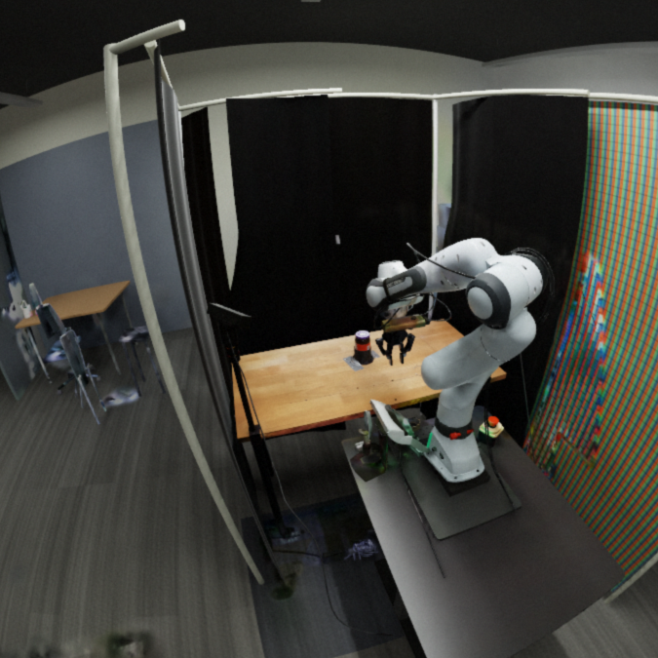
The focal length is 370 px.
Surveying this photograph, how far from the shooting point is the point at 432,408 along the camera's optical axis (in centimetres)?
224.1

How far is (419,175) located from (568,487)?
182.6 cm

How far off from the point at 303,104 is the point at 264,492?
2142mm

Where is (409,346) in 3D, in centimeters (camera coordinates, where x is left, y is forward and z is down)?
(-27.5, 122.3, 5.9)

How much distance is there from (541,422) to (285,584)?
154.8cm

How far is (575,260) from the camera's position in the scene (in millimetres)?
1304

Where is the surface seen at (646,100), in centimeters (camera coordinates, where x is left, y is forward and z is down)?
(-105.4, 72.5, -78.8)

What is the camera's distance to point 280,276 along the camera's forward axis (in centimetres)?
194.0

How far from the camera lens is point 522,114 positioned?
1.21m

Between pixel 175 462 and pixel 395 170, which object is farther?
pixel 175 462

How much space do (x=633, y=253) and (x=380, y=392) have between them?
1.17 metres

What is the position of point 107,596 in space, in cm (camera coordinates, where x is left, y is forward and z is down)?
(121.1, 134.0, 141.0)

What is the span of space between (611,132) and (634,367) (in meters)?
0.91

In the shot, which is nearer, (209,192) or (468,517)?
(468,517)

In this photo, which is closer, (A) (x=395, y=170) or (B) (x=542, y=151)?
(B) (x=542, y=151)

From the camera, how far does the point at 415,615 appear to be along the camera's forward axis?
69.1 centimetres

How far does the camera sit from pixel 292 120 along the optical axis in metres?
1.58

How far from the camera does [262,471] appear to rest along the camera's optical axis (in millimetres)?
1469

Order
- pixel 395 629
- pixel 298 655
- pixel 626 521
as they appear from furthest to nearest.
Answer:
1. pixel 395 629
2. pixel 298 655
3. pixel 626 521

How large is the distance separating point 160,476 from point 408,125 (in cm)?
263.1

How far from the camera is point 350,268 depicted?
206.6 centimetres

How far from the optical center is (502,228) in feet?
5.00

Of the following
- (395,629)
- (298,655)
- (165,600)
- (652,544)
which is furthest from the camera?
(165,600)
